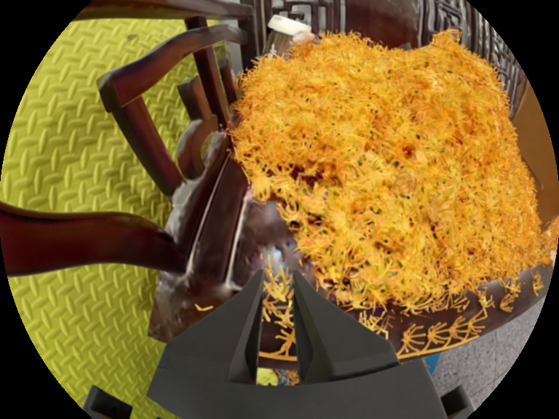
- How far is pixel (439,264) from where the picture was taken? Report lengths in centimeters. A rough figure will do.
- Somewhere near 14 centimeters.
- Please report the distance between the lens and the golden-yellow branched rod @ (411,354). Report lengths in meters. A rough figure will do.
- Its depth is about 0.11 meters.
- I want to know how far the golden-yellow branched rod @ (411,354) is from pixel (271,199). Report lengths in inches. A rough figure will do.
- Close to 8 inches.
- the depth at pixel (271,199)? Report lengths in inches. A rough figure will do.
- Around 8 inches.
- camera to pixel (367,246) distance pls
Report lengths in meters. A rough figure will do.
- That's 0.15 meters.
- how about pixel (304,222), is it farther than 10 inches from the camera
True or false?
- false
